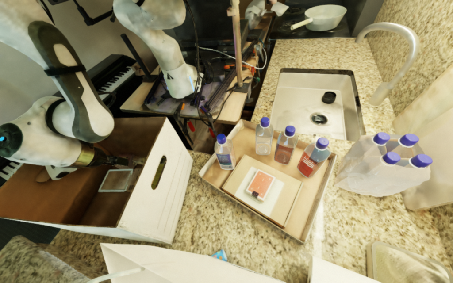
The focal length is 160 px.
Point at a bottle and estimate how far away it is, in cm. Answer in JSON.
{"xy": [315, 152], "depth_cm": 47.0}
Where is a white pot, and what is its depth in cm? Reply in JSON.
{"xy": [335, 14], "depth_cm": 121.5}
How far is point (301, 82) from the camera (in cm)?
103.8
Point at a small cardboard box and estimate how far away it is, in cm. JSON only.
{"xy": [278, 203], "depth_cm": 51.2}
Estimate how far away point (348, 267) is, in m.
0.422
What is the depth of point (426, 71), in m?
0.560
